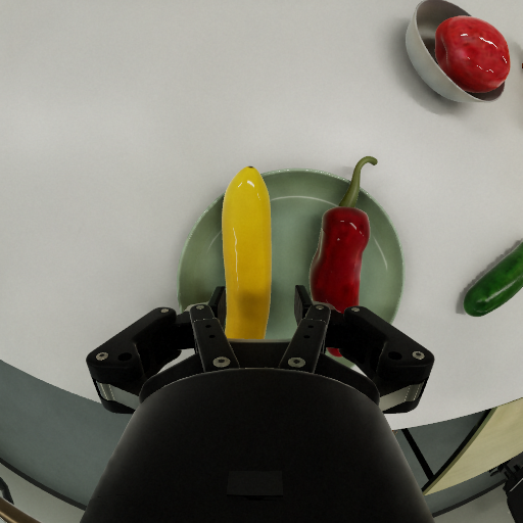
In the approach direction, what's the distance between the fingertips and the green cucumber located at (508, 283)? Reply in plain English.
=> The axial distance from the jaws to the green cucumber located at (508, 283) is 1.8 cm.
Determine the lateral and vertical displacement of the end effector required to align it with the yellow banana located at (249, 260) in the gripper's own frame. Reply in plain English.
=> Aligning the claw with the yellow banana located at (249, 260) in gripper coordinates takes 0.8 cm left and 2.5 cm up.
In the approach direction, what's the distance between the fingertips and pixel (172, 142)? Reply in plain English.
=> The axial distance from the jaws to pixel (172, 142) is 5.1 cm.
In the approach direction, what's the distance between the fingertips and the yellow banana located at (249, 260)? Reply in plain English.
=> The axial distance from the jaws to the yellow banana located at (249, 260) is 0.8 cm.
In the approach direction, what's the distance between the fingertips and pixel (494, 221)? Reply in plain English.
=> The axial distance from the jaws to pixel (494, 221) is 5.7 cm.
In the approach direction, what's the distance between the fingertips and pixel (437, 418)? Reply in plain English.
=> The axial distance from the jaws to pixel (437, 418) is 5.6 cm.
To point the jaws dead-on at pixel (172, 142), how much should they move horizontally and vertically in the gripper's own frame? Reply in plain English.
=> In gripper coordinates, pointing the fingers straight at pixel (172, 142) calls for a shift of 7.7 cm left and 12.1 cm up.
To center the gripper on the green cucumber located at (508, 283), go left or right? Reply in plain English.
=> In the photo, the green cucumber located at (508, 283) is found to the right of the gripper.
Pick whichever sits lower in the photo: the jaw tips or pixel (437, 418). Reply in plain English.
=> Pixel (437, 418) is lower in the photo.
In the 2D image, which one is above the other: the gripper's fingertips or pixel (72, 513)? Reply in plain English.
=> The gripper's fingertips appear above pixel (72, 513) in the 2D image.
